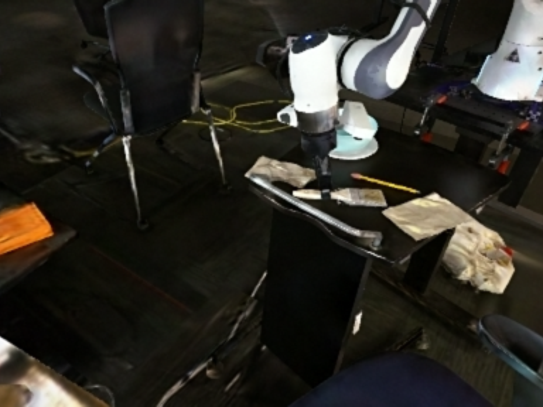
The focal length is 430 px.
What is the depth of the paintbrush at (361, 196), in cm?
96.5
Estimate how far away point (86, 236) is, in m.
1.947
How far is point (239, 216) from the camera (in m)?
2.051
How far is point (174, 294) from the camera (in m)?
1.668
